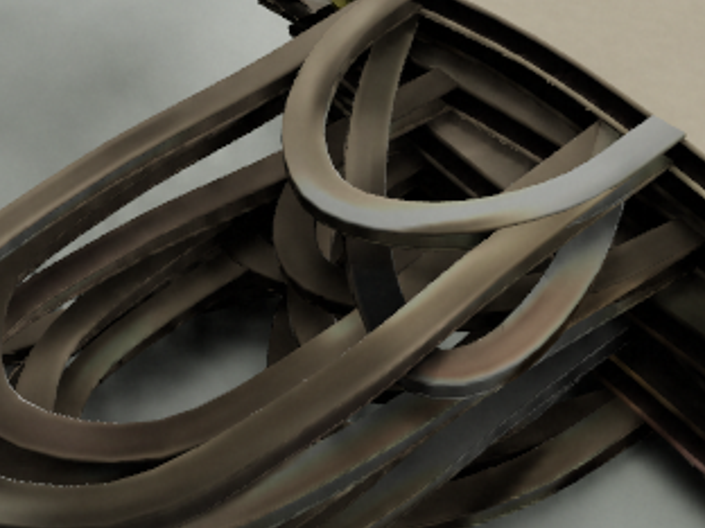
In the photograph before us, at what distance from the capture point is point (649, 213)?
0.511m

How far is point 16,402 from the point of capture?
447 mm

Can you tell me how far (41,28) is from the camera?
0.767 meters

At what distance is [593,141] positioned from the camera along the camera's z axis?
502 mm

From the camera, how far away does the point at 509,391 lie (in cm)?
48.8

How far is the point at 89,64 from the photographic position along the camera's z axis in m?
0.737

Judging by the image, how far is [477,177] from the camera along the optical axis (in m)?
0.560

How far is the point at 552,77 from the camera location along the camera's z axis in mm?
522

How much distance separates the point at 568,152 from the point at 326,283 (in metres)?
0.101

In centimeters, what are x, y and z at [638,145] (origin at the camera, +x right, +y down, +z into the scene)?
(9.9, -4.1, 47.3)

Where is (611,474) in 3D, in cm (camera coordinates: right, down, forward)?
(9.6, 7.8, 51.2)

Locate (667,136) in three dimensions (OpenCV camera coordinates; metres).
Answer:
(0.110, -0.044, 0.474)

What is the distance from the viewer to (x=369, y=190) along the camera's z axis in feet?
1.630
